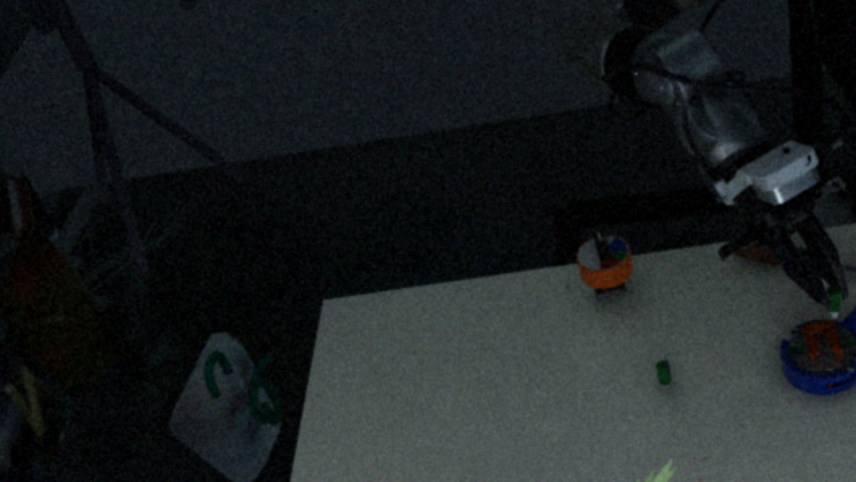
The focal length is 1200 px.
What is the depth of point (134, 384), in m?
2.374
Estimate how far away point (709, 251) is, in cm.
115.9
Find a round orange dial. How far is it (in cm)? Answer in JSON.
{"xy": [598, 266], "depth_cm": 109.8}
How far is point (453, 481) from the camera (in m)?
1.012
